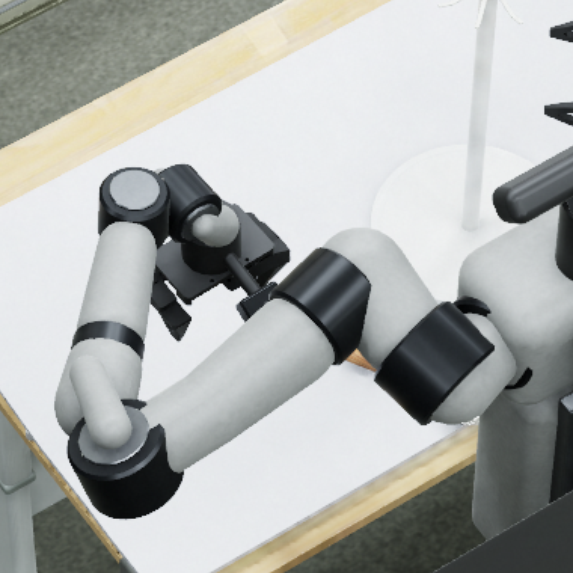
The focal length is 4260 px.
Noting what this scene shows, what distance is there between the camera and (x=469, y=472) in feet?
16.530

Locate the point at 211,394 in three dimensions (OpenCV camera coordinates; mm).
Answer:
(-64, 92, 3638)

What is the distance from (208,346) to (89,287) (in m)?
0.655

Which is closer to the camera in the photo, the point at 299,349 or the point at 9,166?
the point at 299,349

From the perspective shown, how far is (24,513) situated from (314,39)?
23.98 inches

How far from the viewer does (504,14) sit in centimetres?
466.9

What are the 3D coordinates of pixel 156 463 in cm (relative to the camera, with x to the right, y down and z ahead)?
(-11.1, 15.0, 362.0)

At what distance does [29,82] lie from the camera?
537.5 cm

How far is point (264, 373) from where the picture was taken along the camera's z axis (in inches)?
143.51

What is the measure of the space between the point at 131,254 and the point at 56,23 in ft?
5.529

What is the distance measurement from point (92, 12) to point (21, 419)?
1185mm

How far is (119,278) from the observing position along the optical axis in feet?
12.334

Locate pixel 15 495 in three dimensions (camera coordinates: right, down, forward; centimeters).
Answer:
(-29.5, 22.7, 464.7)

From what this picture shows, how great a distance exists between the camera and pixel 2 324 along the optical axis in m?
4.427

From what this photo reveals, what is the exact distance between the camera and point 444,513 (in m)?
5.005

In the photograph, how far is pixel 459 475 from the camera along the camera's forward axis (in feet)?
16.522

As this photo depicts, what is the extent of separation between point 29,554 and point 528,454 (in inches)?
42.26

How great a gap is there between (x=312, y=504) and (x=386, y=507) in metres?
0.080

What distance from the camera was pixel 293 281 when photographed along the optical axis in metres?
3.677
